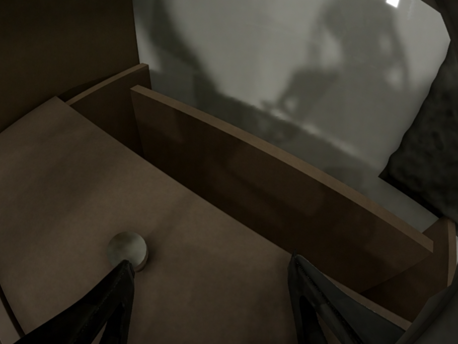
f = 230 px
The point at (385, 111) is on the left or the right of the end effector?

right

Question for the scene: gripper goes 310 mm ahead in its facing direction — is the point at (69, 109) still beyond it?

no

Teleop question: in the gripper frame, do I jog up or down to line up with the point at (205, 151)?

down

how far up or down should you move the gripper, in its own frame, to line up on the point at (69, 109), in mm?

up 43 mm

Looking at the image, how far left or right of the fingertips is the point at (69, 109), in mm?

left 170 mm

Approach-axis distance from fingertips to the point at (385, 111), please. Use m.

0.12 m

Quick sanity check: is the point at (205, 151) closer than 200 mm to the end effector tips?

no

